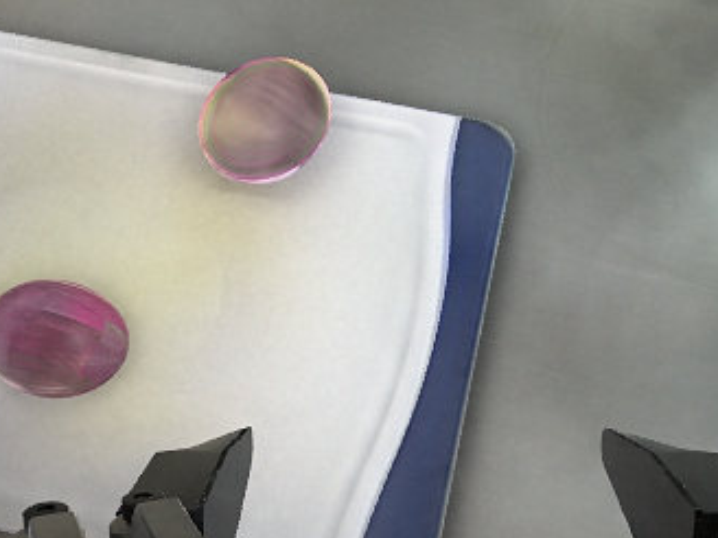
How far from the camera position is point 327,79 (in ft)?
1.373

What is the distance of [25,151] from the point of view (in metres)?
0.392

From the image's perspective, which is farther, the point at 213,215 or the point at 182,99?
the point at 182,99

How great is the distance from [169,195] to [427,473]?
14.9 cm

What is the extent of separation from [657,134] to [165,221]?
0.206 m

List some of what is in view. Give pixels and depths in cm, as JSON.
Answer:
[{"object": "red onion", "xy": [66, 351], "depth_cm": 33.2}]

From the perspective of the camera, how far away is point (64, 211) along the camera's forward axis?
0.379m

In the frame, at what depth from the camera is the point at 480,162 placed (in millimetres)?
385

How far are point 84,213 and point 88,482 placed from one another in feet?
0.353

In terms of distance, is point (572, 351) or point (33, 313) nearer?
point (33, 313)

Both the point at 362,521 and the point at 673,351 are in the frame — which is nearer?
the point at 362,521

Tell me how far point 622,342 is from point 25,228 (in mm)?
234

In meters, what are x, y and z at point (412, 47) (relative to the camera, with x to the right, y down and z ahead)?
(0.024, -0.098, 0.426)

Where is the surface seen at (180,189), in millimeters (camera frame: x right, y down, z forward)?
(-71, -32, 382)

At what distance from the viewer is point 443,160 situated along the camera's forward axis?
386 mm

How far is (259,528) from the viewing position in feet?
1.055

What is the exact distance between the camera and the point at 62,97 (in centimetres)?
40.4

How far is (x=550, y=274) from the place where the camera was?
0.374 m
